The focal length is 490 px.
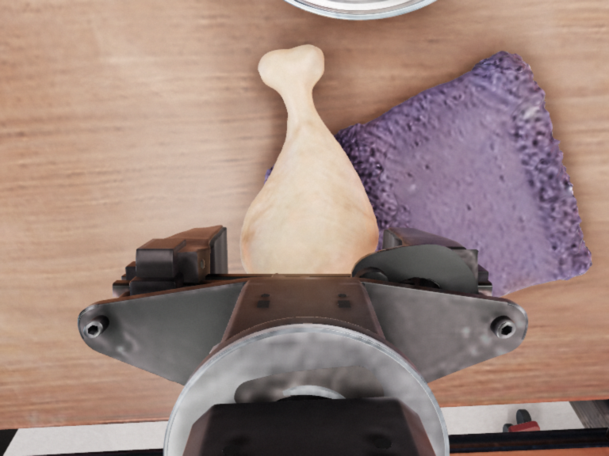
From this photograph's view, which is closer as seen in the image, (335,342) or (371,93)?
(335,342)

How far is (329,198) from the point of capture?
0.548 ft

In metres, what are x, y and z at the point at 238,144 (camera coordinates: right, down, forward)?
(-0.027, -0.034, 0.198)

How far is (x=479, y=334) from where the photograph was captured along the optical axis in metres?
0.113

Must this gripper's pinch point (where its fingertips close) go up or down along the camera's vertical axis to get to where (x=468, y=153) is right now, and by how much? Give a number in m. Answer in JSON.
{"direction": "up", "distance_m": 0.038}

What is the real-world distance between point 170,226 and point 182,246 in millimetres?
86

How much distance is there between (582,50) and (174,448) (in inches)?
7.53

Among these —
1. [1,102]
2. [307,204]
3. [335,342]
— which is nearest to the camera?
[335,342]

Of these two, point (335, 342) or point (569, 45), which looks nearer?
point (335, 342)

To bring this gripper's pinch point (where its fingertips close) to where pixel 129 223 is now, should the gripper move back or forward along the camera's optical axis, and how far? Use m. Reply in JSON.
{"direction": "forward", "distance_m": 0.039}

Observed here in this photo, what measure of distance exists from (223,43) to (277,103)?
1.14 inches

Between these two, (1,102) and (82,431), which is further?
(82,431)

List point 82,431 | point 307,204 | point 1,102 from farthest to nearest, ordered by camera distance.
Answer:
1. point 82,431
2. point 1,102
3. point 307,204

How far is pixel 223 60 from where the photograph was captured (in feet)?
0.597

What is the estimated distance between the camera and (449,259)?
119 mm

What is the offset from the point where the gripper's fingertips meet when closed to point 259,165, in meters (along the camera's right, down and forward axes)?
(-0.018, -0.035, 0.026)

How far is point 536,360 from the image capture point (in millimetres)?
259

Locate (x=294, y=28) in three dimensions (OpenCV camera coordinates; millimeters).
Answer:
(-4, -72, 177)

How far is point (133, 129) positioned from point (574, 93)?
0.171m

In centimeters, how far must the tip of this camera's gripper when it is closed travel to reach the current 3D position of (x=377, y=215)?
3.7

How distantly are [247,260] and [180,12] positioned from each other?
91 mm

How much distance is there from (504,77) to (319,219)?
0.080 metres

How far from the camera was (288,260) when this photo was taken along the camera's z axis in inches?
6.62

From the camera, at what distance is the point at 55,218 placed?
0.214 m

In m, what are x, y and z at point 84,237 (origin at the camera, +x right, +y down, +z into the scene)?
(-0.097, 0.004, 0.218)

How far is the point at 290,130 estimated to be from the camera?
0.172 meters

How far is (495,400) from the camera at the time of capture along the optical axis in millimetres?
274
